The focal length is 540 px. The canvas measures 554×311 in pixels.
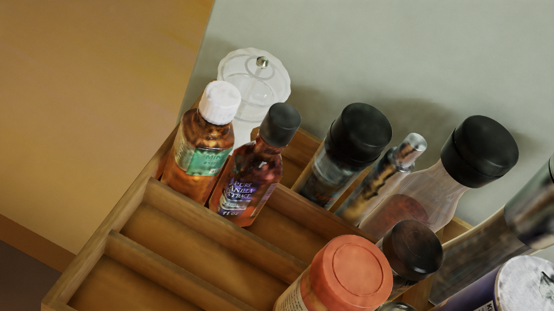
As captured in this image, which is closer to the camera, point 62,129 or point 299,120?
point 299,120

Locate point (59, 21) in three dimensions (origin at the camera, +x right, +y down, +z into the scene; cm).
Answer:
(-72.7, -44.7, 179.7)

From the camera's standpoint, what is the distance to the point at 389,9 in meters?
0.42

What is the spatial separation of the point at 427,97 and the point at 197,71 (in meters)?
0.23

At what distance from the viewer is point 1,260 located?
1.31 m

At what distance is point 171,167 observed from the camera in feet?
1.44

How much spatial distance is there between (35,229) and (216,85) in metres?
1.17

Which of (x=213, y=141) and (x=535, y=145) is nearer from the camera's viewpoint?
(x=213, y=141)

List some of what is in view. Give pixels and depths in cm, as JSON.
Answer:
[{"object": "dark bottle", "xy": [256, 163], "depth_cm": 41.3}, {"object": "orange bottle", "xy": [193, 179], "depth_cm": 43.6}, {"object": "slim mill", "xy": [374, 195], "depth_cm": 45.8}]

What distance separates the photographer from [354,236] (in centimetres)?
39.0

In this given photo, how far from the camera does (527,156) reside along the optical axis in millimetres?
466

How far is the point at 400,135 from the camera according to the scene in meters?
0.50

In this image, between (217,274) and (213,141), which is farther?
(217,274)

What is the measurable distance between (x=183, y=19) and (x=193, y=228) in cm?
166.6

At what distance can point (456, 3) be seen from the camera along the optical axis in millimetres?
396

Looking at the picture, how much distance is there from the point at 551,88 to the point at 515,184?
0.363 ft

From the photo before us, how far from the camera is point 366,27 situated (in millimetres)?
437

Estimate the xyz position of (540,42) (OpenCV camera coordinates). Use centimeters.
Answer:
(19.3, -8.2, 39.4)
